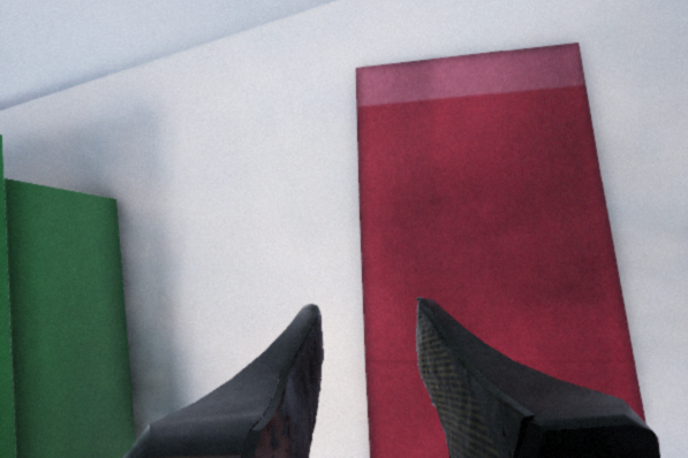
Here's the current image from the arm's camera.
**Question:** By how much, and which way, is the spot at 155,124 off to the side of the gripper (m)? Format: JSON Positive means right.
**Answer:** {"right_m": -0.131}

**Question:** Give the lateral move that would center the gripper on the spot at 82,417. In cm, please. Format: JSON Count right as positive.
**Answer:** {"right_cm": -14.4}

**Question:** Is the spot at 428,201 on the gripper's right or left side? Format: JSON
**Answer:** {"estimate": "right"}

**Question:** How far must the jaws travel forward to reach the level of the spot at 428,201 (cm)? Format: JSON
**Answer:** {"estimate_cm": 5.7}

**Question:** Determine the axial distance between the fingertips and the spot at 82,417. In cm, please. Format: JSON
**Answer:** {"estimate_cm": 2.4}

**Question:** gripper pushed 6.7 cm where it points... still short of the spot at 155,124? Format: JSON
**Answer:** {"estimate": true}

